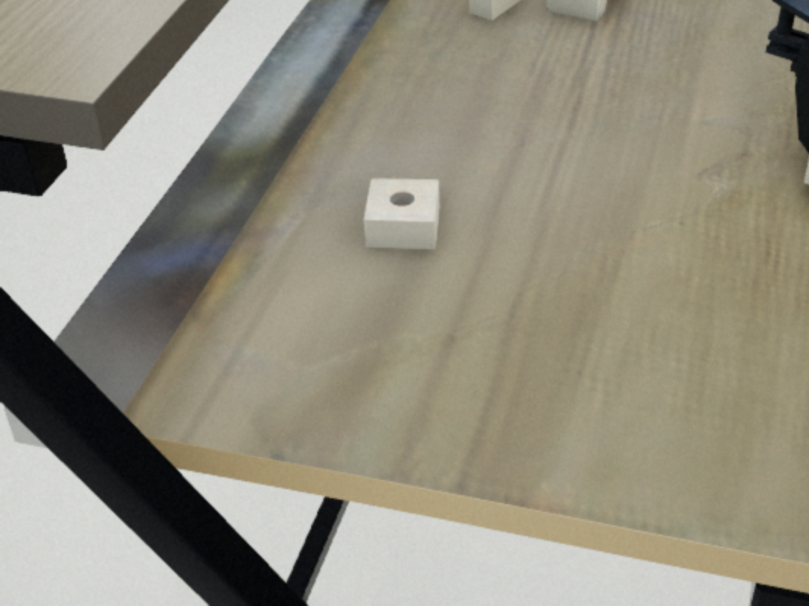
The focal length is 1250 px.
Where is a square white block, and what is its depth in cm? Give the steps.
Position in the image: (398, 207)
Opposite edges: (364, 214), (438, 214)
Size in pixels = 438 - 364 = 74 px
True size ~ 3.0 cm
Distance = focal length * true size / size in pixels = 1250 * 3.0 / 74 = 50.7 cm
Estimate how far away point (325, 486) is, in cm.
43.1
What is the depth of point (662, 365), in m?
0.47
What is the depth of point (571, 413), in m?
0.45
